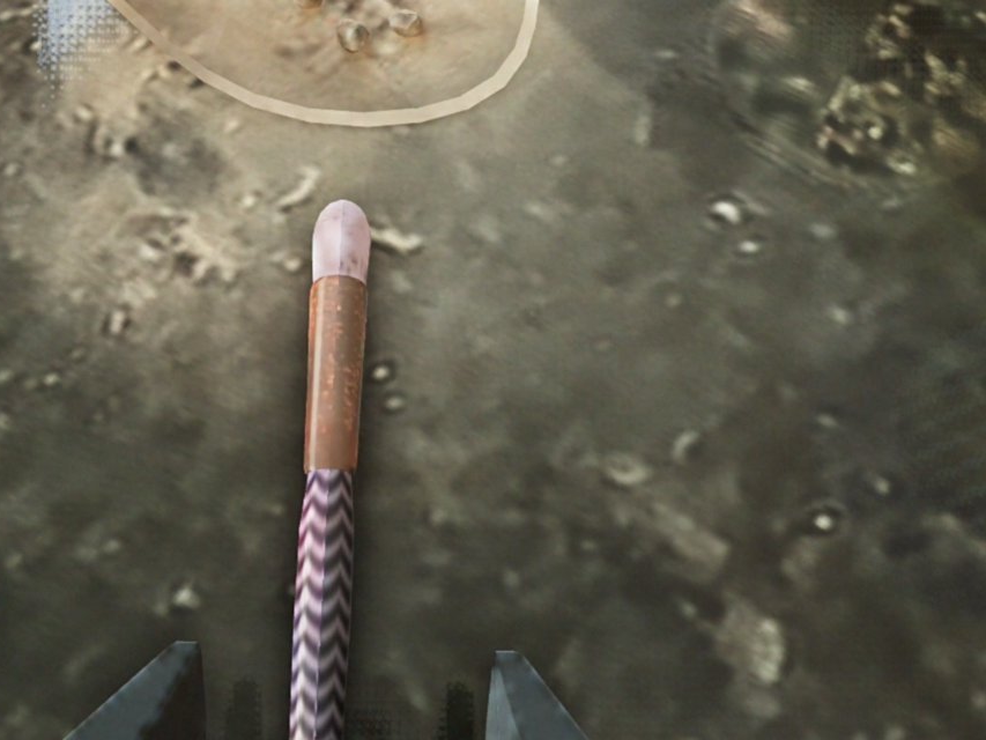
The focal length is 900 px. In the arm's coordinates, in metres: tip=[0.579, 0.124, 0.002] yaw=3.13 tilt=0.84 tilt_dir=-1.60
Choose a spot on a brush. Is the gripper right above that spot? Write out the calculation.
Brush: at (317, 612)
Where the gripper would land: (349, 698)
Error right in the picture ≈ -0.005 m
Error up in the picture ≈ 0.011 m
Picture right, in the arm's axes = (cos(yaw), sin(yaw)) = (cos(3.13), sin(3.13)) = (-1.000, 0.012)
Picture up, in the arm's axes = (-sin(yaw), cos(yaw)) = (-0.012, -1.000)
Move = error right × picture right + error up × picture up = -0.005 × (-1.000, 0.012) + 0.011 × (-0.012, -1.000) = (0.005, -0.011) m
New position = tip + move = (0.579, 0.124) + (0.005, -0.011) = (0.584, 0.113) m
Distance to move = √(0.005² + (-0.011)²) = 0.012 m
Lined up (within 0.02 m)? 0.012 < 0.02, so yes
